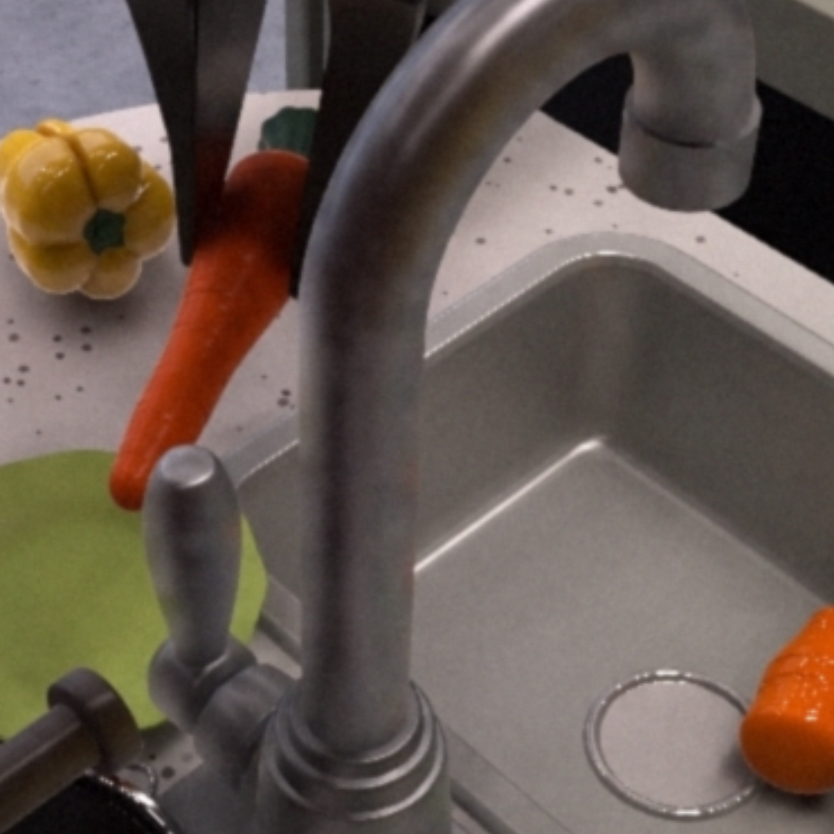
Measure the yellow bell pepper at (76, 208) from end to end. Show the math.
Real span ≈ 5.9 cm
Opposite edges: (5, 137), (140, 271)
Span in the image = √((140 − 5)² + (271 − 137)²) = 190 px
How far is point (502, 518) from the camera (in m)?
0.653
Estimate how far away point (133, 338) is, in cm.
61.8
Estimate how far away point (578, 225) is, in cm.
64.7
